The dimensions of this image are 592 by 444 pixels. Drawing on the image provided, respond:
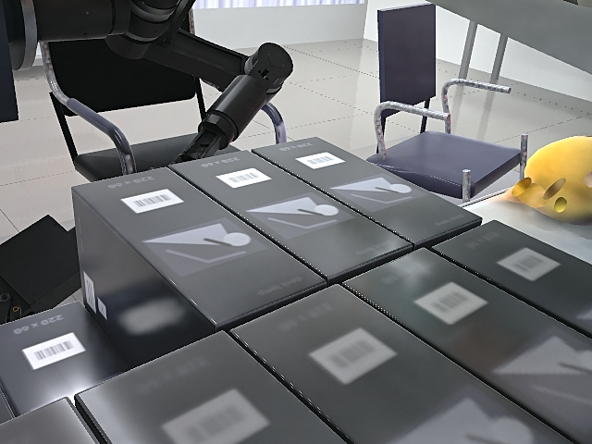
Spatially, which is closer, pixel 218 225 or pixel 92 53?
pixel 218 225

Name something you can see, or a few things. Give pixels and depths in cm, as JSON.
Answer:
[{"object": "chair", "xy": [431, 162], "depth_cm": 206.1}, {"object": "yellow plush", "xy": [581, 169], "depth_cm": 78.1}]

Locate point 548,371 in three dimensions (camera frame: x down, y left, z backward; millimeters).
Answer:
(70, -119, -277)

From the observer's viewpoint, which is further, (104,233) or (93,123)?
(93,123)

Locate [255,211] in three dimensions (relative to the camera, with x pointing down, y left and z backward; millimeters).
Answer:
(-7, 27, -401)

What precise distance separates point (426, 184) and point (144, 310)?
170.7 centimetres

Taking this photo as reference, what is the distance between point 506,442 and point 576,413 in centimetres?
4.1

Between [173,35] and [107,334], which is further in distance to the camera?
[173,35]

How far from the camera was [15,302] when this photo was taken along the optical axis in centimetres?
69.6

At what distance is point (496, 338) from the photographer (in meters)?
0.297

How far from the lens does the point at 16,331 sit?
1.399 ft

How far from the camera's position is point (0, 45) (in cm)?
77.5

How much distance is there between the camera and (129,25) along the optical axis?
949 millimetres

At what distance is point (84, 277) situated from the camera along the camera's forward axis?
43.9 centimetres

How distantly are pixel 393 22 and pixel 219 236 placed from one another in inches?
70.97

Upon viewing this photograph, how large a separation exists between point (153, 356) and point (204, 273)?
7.6 centimetres

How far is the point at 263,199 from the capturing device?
41.8 centimetres

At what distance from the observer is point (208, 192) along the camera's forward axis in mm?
421
